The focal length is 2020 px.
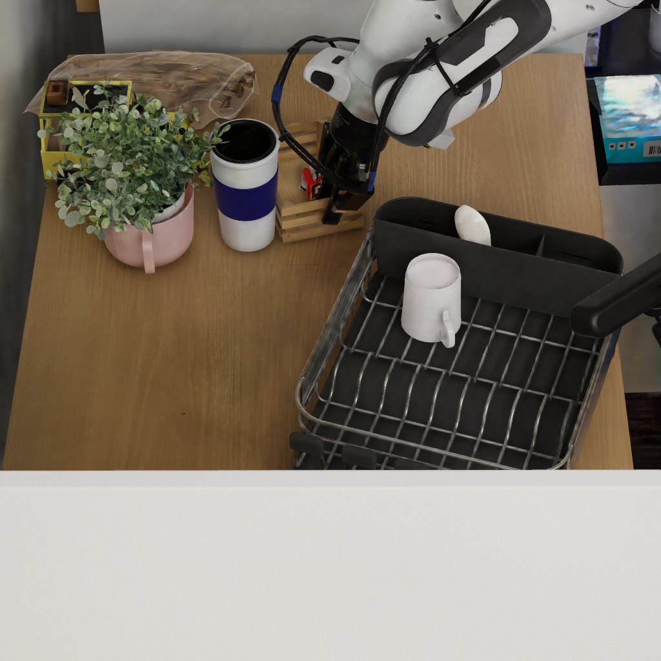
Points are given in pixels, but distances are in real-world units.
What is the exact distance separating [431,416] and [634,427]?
1.125 m

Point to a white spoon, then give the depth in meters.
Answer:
(465, 223), 2.362 meters

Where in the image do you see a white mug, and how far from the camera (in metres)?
[430, 323], 2.377 metres

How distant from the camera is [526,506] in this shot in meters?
1.530

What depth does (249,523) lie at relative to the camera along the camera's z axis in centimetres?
154.7

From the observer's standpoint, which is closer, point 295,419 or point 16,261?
point 295,419

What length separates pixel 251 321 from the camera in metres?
2.496

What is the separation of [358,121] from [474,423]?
1.300ft

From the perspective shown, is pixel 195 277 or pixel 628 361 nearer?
pixel 195 277

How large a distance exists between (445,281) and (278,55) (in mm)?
624

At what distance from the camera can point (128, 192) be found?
2.418 meters

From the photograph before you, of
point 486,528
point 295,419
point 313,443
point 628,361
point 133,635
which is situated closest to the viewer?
point 486,528

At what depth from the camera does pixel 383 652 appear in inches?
65.87

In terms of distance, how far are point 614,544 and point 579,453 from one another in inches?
27.28

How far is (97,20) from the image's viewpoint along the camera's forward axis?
375.2 centimetres

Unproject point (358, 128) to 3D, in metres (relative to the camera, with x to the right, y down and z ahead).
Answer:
(0.034, -0.245, 2.440)

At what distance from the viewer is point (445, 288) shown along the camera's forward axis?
2.344m

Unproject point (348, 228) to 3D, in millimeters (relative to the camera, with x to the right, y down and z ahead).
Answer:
(24, -132, 2603)

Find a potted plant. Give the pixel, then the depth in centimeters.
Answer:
(155, 204), 242.9 centimeters

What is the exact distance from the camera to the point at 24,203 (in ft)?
9.524
